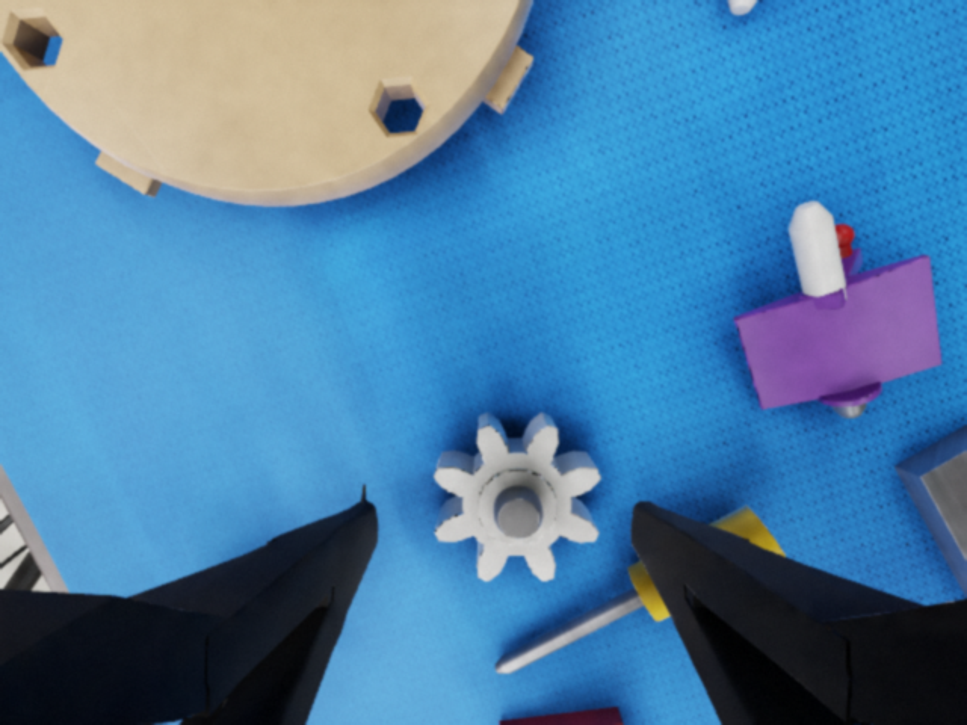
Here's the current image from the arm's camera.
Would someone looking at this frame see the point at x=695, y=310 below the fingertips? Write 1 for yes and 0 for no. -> 0
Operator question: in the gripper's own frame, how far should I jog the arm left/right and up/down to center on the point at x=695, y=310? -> right 0.051 m, up 0.057 m
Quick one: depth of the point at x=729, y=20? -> 0.109 m
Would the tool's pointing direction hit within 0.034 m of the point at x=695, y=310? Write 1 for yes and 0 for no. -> 0
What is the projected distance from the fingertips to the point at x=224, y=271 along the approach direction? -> 0.008 m
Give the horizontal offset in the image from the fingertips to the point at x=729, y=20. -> right 0.054 m
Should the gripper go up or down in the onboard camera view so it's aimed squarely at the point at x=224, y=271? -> up
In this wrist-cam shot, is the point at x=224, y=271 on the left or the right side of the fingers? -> left
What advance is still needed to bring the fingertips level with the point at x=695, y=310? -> 0.007 m
